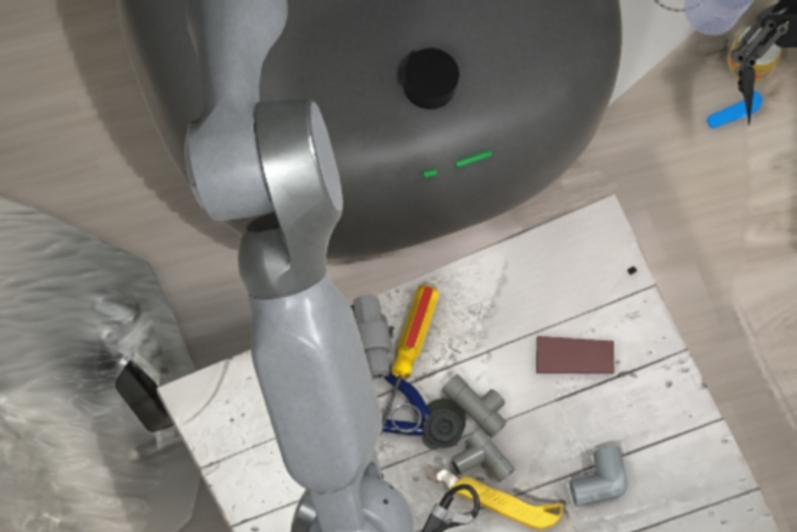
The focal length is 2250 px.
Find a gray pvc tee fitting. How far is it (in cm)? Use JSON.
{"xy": [460, 463], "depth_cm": 237.7}
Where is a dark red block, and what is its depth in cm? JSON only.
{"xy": [558, 356], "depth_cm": 243.5}
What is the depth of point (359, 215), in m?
2.502
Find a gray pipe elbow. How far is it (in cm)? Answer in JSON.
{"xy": [600, 485], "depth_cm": 237.1}
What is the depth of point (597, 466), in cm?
238.8
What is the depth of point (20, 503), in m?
2.541
